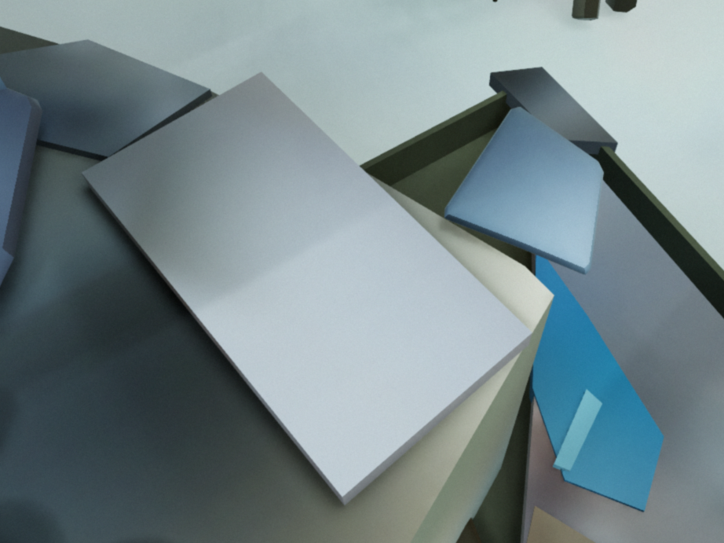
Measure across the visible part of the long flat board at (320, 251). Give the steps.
Physical span: about 8.0 cm
Opposite edges: (212, 339), (390, 196)
Apparent span = sqrt((390 - 212)^2 + (339 - 196)^2) = 228 px
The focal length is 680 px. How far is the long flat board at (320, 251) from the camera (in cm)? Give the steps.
Depth = focal length * physical span / apparent span = 680 * 8.0 / 228 = 23.9 cm
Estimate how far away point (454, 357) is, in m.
0.210
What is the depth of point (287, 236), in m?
0.238
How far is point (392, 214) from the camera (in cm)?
24.3
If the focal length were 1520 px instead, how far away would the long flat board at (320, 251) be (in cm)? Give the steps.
Depth = focal length * physical span / apparent span = 1520 * 8.0 / 228 = 53.3 cm
